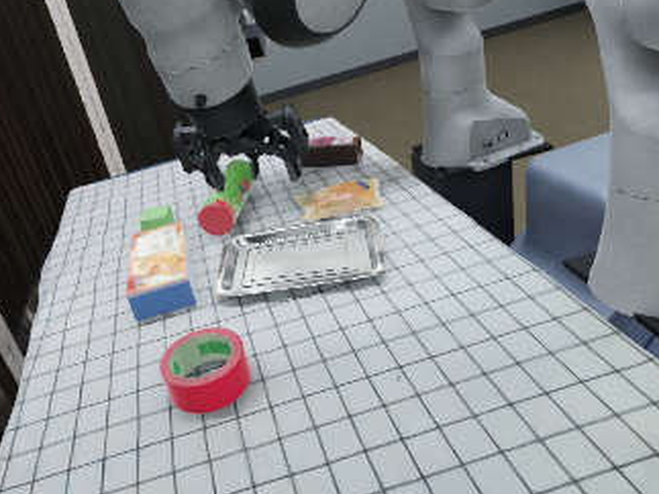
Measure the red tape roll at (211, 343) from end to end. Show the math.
Actual span ≈ 9.7 cm
Endpoints: (165, 384), (246, 357)
Span in pixels = √((246 − 165)² + (384 − 357)²) = 85 px
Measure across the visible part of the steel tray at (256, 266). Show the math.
Actual span ≈ 25.5 cm
Endpoints: (218, 268), (381, 243)
Span in pixels = √((381 − 218)² + (268 − 243)²) = 165 px
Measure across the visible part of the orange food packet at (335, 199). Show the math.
Actual span ≈ 13.9 cm
Endpoints: (304, 206), (379, 190)
Span in pixels = √((379 − 304)² + (206 − 190)²) = 77 px
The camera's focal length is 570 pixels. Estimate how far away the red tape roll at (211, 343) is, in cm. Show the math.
Depth = focal length × actual span / span in pixels = 570 × 9.7 / 85 = 65.0 cm
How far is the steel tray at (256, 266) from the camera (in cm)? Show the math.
Depth = focal length × actual span / span in pixels = 570 × 25.5 / 165 = 88.1 cm
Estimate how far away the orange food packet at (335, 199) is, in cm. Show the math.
Depth = focal length × actual span / span in pixels = 570 × 13.9 / 77 = 102.9 cm
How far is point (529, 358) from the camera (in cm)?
61.8
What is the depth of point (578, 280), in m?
0.929
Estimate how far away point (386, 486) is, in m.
0.521
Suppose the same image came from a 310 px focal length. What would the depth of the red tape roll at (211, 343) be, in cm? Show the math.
Depth = focal length × actual span / span in pixels = 310 × 9.7 / 85 = 35.4 cm
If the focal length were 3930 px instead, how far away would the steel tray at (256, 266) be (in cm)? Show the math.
Depth = focal length × actual span / span in pixels = 3930 × 25.5 / 165 = 607.4 cm
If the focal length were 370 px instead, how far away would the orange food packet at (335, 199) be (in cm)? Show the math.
Depth = focal length × actual span / span in pixels = 370 × 13.9 / 77 = 66.8 cm
